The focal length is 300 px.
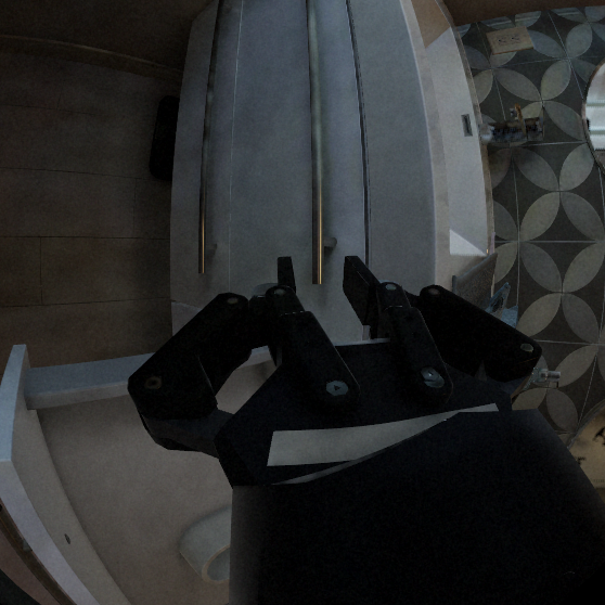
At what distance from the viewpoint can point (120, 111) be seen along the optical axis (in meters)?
0.716

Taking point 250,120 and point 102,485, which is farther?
point 250,120

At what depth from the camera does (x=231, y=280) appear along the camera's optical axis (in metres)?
0.460

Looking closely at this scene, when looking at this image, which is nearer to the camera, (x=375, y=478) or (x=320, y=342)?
(x=375, y=478)

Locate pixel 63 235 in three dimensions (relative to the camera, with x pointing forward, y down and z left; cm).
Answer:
(67.1, -17.0, 68.8)

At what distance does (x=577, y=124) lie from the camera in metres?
0.405

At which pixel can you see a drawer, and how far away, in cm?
(191, 264), 54.6 cm

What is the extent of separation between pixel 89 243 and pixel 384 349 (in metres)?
0.935

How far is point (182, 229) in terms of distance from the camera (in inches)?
22.15

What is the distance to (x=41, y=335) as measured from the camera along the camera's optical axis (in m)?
0.652

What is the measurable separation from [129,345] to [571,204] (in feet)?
4.192

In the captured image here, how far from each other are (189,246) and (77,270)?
18.70 inches

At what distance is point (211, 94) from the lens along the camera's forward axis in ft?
1.375

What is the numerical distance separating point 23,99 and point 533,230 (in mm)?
1412

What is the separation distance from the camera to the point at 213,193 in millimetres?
476

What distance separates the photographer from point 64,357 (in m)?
0.711

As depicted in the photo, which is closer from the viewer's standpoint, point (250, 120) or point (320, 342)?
point (320, 342)

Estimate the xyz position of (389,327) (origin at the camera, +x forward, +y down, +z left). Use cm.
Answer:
(10.0, 0.9, -2.9)
